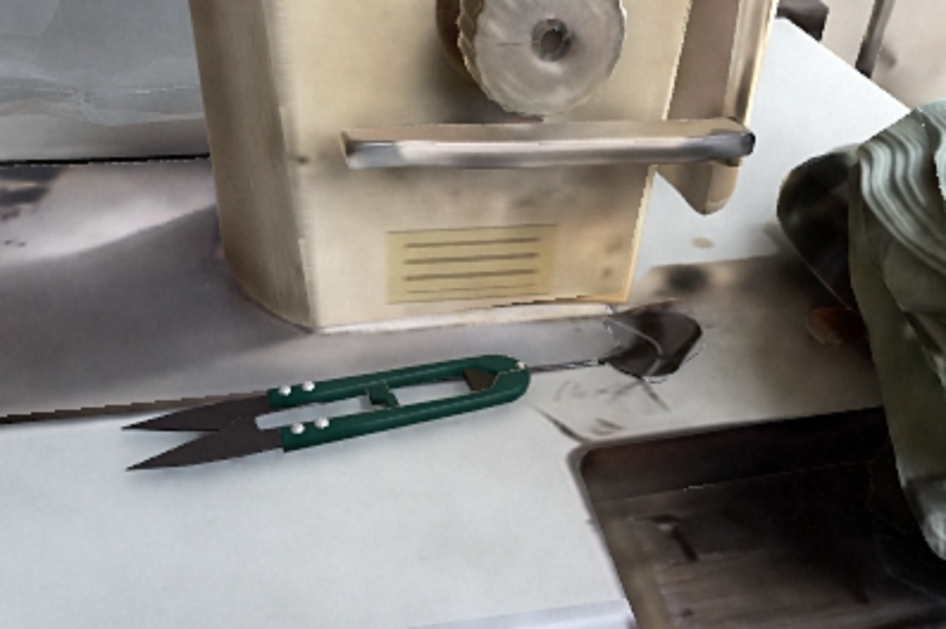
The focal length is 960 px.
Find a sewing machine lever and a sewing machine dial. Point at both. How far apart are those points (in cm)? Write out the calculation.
Sewing machine lever: at (506, 148), depth ≈ 28.0 cm
Sewing machine dial: at (563, 36), depth ≈ 26.5 cm
Offset in the image plane ≈ 3.1 cm
Depth offset = 28.0 - 26.5 = 1.5 cm
Total distance = √(offset in the image plane² + depth offset²) = √(3.1² + 1.5²) = 3.4 cm
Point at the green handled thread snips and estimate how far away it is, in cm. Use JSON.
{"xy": [506, 380], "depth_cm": 31.5}
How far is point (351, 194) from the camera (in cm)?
31.1
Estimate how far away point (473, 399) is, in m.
0.307
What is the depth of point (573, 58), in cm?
26.9
